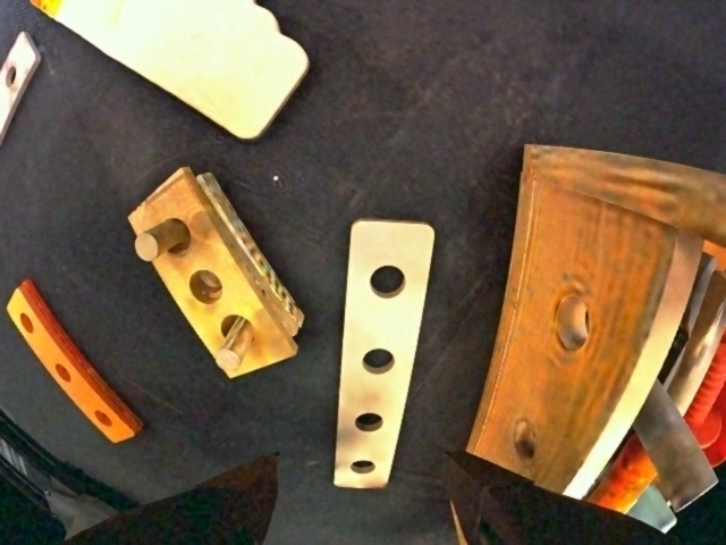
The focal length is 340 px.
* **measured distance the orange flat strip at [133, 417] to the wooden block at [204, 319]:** 11.2 cm
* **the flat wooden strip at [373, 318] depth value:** 12.6 cm
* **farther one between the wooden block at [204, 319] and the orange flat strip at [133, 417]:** The orange flat strip
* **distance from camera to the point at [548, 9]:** 8.8 cm
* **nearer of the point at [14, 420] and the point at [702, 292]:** The point at [702, 292]
